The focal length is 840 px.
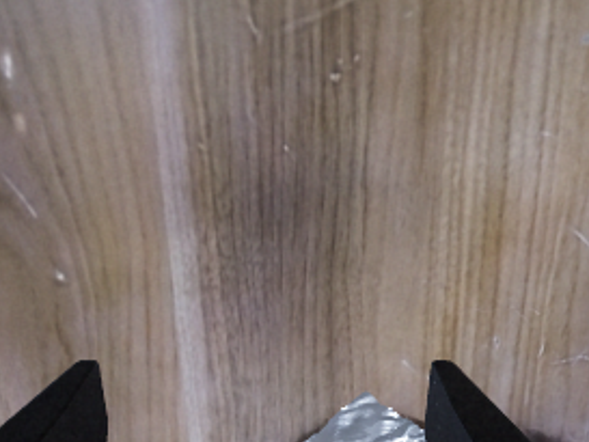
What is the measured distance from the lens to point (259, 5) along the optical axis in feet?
0.940

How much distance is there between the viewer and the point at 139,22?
28.5 cm

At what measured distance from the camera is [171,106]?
11.95 inches

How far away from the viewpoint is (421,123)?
321 mm

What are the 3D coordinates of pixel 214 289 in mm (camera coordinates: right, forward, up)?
(-34, 353, -29)

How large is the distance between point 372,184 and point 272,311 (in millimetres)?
74

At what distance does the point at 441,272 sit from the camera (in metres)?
0.363

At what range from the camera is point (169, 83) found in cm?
29.8

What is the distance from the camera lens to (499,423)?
10.0cm

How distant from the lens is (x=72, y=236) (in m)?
0.329

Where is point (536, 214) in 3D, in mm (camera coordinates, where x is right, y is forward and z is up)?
(102, 352, 3)

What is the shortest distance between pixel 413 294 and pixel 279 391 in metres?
0.079

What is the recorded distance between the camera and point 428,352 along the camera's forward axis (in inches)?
15.33

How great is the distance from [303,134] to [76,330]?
0.131 meters

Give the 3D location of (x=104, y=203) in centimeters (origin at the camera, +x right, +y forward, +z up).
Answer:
(-7.3, 32.3, 0.7)
